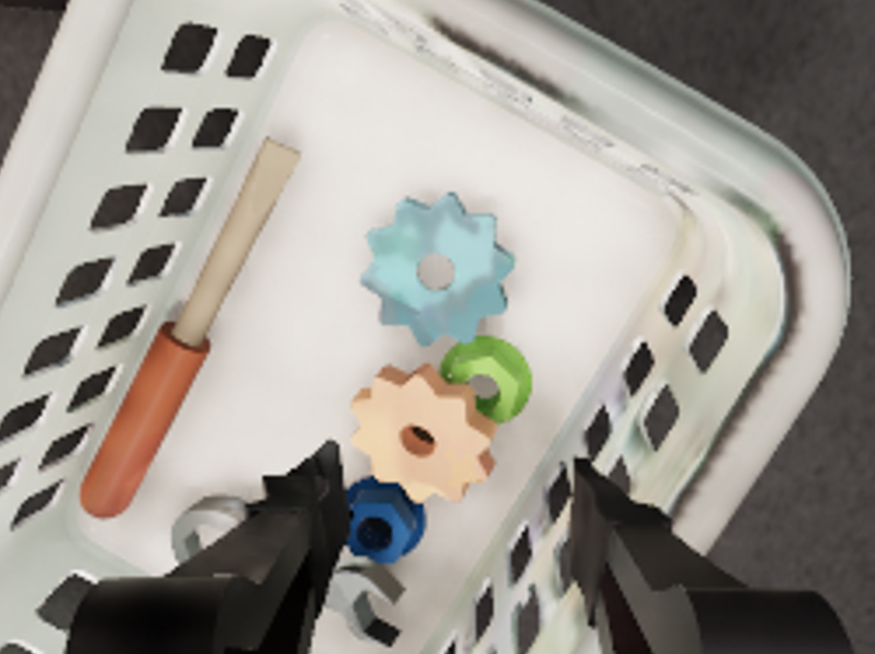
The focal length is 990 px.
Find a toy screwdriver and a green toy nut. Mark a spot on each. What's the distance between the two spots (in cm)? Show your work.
Toy screwdriver: at (103, 498), depth ≈ 35.7 cm
Green toy nut: at (460, 365), depth ≈ 33.4 cm
Offset across the image ≈ 13.8 cm
Depth offset = 35.7 − 33.4 = 2.3 cm
Distance = √(offset across the image² + depth offset²) = √(13.8² + 2.3²) = 14.0 cm
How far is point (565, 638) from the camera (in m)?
0.259
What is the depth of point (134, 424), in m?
0.349
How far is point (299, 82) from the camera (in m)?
0.336
